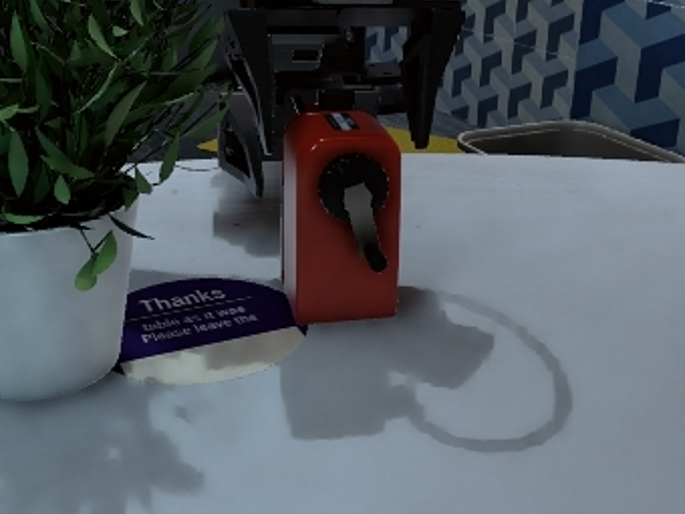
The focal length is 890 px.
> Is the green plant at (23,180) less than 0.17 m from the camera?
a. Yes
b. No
b. No
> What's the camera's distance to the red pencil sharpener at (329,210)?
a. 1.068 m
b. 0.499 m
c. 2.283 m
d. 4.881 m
b. 0.499 m
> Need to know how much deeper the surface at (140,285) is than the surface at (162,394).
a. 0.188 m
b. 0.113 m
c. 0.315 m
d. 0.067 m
b. 0.113 m
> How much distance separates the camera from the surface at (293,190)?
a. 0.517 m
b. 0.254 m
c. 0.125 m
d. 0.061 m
a. 0.517 m
